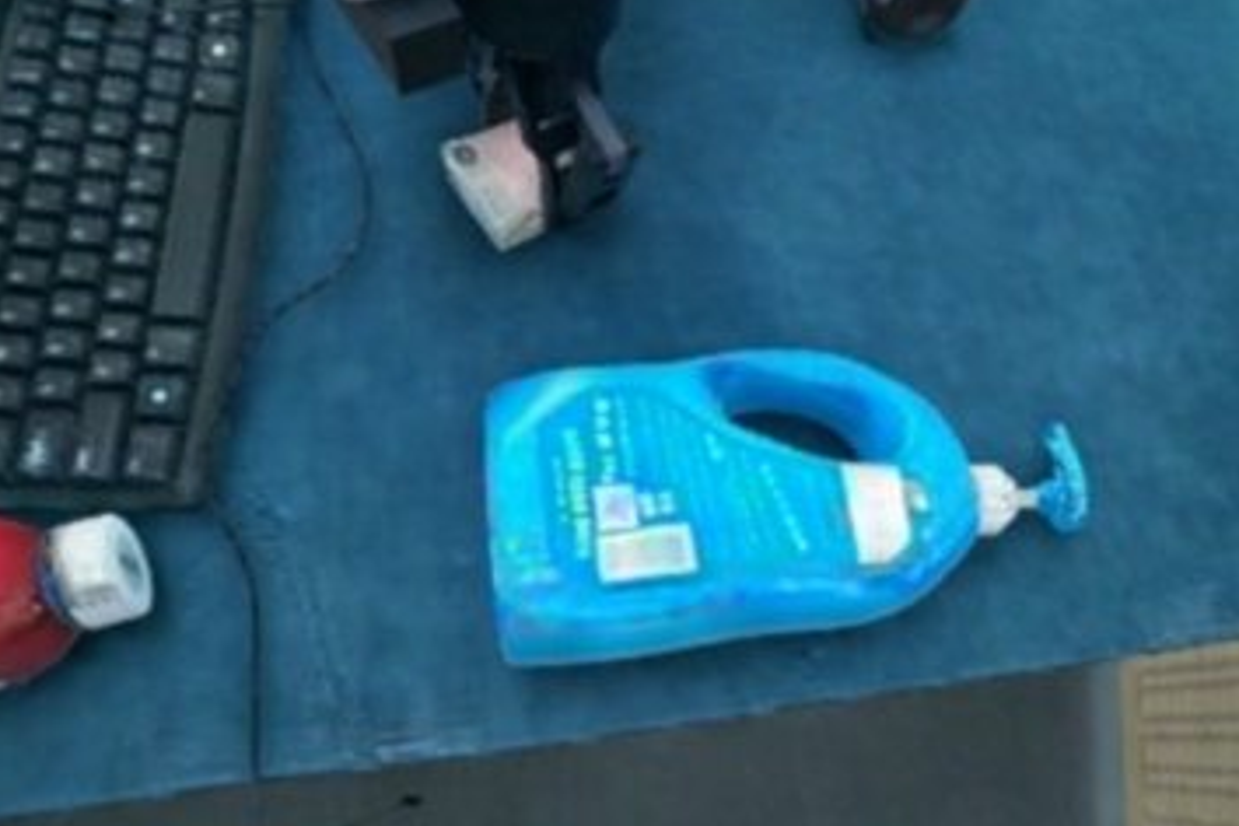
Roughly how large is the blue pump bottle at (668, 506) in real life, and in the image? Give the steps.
Actual size ≈ 21.6 cm
Edge pixels: (490, 524), (972, 476)
Size in the image = √((972 - 490)² + (524 - 476)²) = 484 px
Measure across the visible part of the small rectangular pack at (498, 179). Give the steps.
Actual size ≈ 5.5 cm
Edge pixels: (476, 135), (527, 237)
Size in the image = √((527 - 476)² + (237 - 135)²) = 114 px
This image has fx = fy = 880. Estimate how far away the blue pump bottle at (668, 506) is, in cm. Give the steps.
Depth = focal length · actual size / size in the image = 880 · 21.6 / 484 = 39.3 cm
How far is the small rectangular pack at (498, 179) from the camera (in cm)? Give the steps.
Depth = focal length · actual size / size in the image = 880 · 5.5 / 114 = 42.5 cm
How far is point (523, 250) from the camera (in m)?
0.461
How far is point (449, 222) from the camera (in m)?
0.456
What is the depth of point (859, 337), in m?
0.490
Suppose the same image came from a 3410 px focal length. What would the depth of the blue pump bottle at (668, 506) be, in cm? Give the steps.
Depth = focal length · actual size / size in the image = 3410 · 21.6 / 484 = 152.2 cm
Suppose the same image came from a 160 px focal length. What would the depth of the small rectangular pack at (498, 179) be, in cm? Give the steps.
Depth = focal length · actual size / size in the image = 160 · 5.5 / 114 = 7.7 cm
